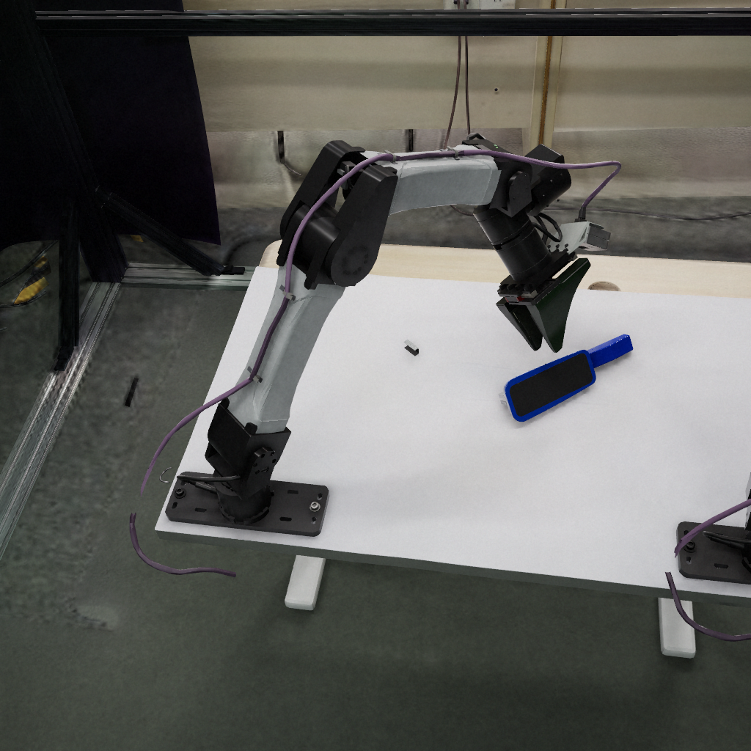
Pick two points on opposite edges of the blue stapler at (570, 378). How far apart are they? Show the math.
Real span ≈ 5.6 cm
Endpoints: (559, 357), (577, 392)
Span in pixels = √((577 − 559)² + (392 − 357)²) = 39 px
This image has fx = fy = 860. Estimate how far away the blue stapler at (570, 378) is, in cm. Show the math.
Distance = focal length × real span ÷ span in pixels = 860 × 5.6 ÷ 39 = 123.5 cm
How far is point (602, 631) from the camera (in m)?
1.621
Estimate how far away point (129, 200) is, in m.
2.331
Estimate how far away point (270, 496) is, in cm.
107.2
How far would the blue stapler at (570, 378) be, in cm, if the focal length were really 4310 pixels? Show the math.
Distance = focal length × real span ÷ span in pixels = 4310 × 5.6 ÷ 39 = 618.9 cm
